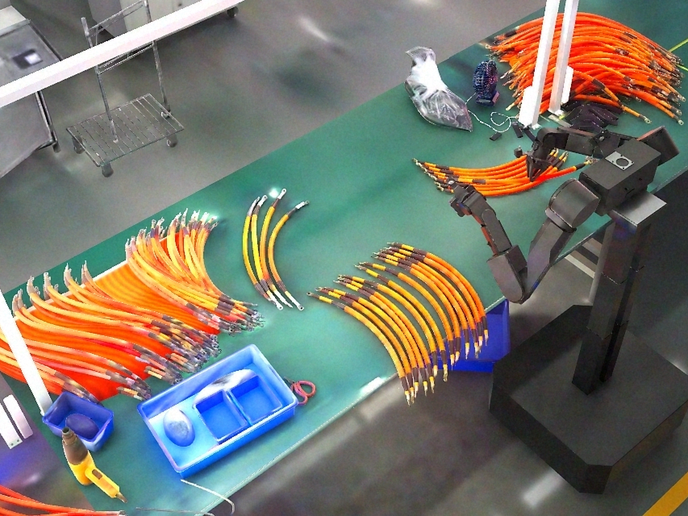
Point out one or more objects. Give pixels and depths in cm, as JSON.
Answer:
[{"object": "orange cable", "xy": [480, 333], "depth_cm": 307.7}, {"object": "blue plastic tray", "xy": [202, 439], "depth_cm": 283.8}, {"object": "small blue bin", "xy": [68, 404], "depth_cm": 290.2}]

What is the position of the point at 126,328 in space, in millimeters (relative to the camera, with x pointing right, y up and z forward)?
(-721, -234, 2971)

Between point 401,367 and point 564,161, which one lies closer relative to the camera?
point 401,367

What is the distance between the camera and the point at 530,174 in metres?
3.431

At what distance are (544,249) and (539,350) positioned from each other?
2.924 ft

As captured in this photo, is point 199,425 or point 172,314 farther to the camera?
point 172,314

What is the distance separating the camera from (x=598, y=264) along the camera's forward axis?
13.045ft

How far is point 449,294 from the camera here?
3196 millimetres

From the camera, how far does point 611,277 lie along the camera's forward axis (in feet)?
9.986

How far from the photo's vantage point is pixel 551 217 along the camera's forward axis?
2.828m

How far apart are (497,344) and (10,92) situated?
97.95 inches

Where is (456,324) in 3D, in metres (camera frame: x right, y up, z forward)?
(0.387, -0.230, 3.102)

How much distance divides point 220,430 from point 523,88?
6.795 feet

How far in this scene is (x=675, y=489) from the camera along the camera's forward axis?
3.487 m

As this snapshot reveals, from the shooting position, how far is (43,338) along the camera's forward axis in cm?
299.3

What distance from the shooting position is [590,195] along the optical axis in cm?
275.2

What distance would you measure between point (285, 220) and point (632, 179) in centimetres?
132.1
